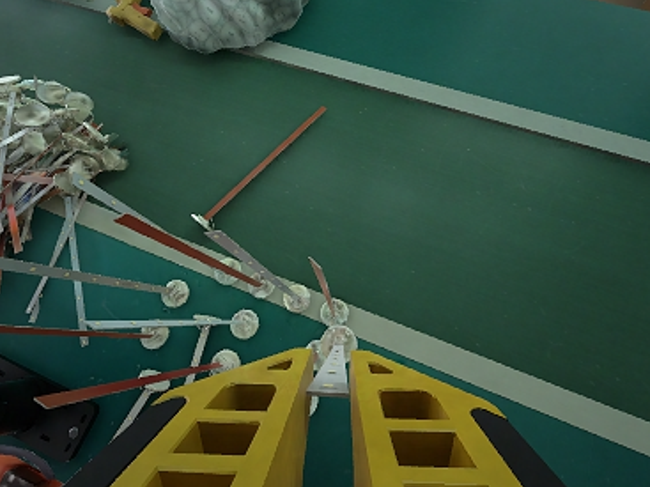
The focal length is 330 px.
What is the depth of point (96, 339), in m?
0.47
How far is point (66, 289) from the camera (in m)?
0.50
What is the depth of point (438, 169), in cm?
54.8
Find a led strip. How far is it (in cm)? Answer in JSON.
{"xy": [332, 340], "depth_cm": 35.5}
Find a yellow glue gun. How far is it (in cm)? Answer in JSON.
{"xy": [137, 16], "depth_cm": 65.4}
